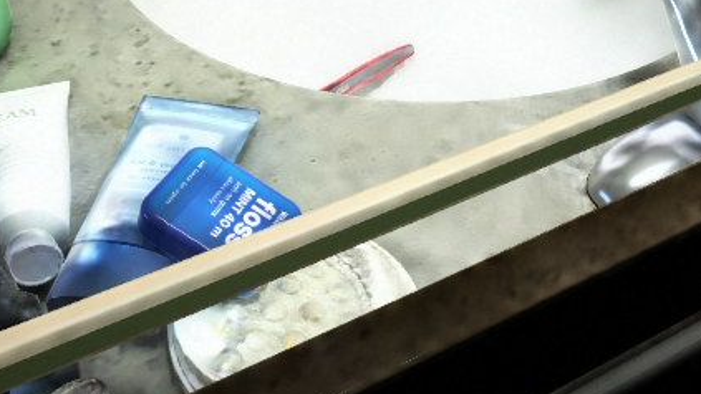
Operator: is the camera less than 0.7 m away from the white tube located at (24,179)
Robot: yes
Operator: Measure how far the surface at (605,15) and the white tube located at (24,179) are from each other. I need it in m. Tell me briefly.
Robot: It comes to 0.481 m.
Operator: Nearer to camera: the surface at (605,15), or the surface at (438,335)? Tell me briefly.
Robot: The surface at (438,335) is closest.
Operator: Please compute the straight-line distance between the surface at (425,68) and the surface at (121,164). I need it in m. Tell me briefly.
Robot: Close to 0.325 m.
